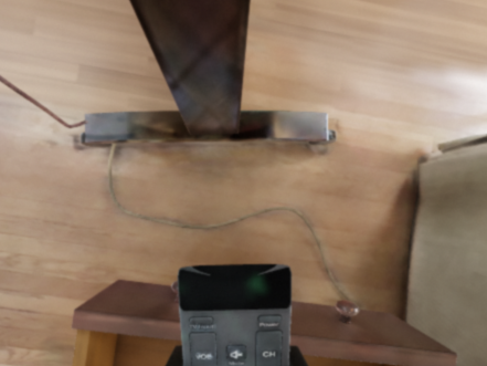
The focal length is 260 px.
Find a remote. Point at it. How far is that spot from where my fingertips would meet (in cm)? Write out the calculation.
Where the fingertips would meet: at (236, 363), depth ≈ 12.3 cm
Remote: at (243, 328), depth ≈ 9.8 cm
Forward = object depth - fingertip depth = 9.8 - 12.3 = -2.5 cm
Right of the fingertips ≈ 0.2 cm
Down from the fingertips ≈ -2.8 cm
Distance = √(forward² + right² + down²) = √((-2.5)² + 0.2² + (-2.8)²) = 3.8 cm
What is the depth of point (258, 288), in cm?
10.0
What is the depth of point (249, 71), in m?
0.764
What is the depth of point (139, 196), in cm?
74.8
